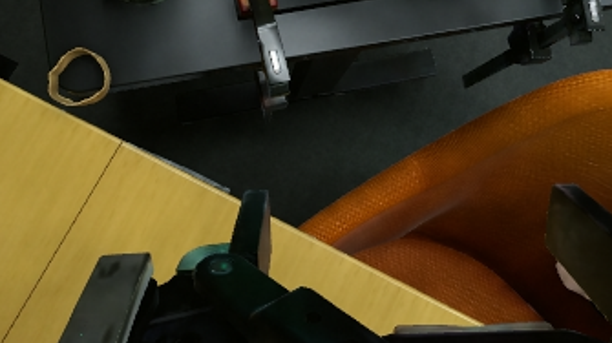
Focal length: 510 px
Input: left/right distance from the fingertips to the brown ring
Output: 210 millimetres to the left
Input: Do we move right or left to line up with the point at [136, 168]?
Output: left
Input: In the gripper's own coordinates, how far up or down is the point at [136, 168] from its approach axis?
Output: 73 millimetres down
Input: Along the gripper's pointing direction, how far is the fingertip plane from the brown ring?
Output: roughly 224 millimetres
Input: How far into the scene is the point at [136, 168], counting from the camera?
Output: roughly 379 millimetres
